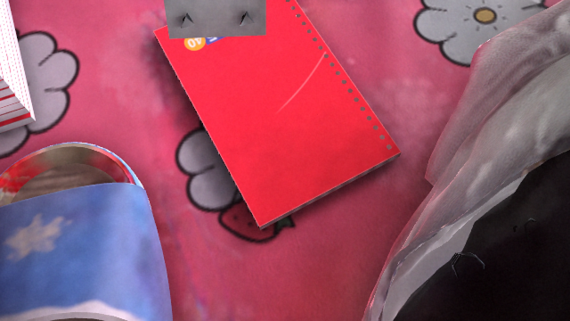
camera range to the red notebook near [282, 147] (inches) = 10.2
lens-to-pixel [93, 314] distance (inches) = 7.1
foreground pick, pixel [126, 296] vs pixel [490, 45] = pixel [126, 296]
real distance pixel [133, 186] to the red notebook near [282, 147] (inches) = 2.9
pixel [215, 28] depth value (inches) = 5.6
farther from viewpoint pixel [167, 132] vs pixel [133, 186] = pixel [167, 132]
